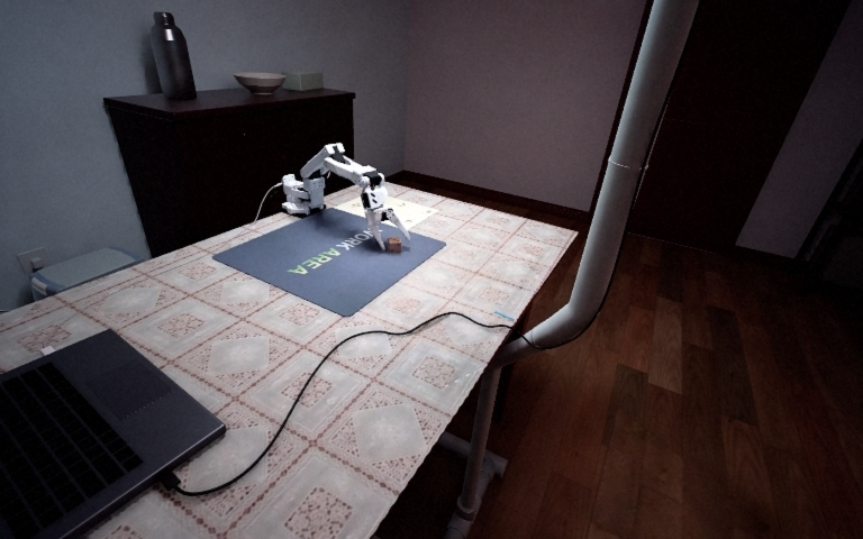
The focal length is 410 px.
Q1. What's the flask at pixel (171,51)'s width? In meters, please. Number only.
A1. 0.13

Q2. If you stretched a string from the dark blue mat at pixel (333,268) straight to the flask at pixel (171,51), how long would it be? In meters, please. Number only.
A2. 1.37

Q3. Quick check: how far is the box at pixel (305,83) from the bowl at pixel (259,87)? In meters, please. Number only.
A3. 0.33

